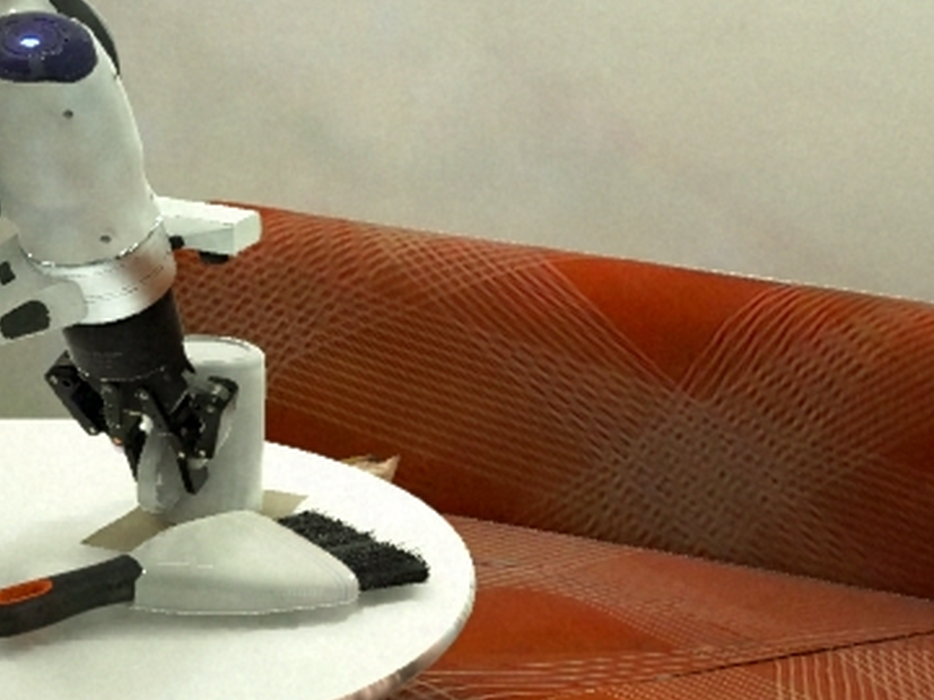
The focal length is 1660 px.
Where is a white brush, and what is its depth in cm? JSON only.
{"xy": [232, 543], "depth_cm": 110.4}
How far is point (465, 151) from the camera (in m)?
2.282
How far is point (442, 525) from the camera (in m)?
1.271
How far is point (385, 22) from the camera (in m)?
2.258
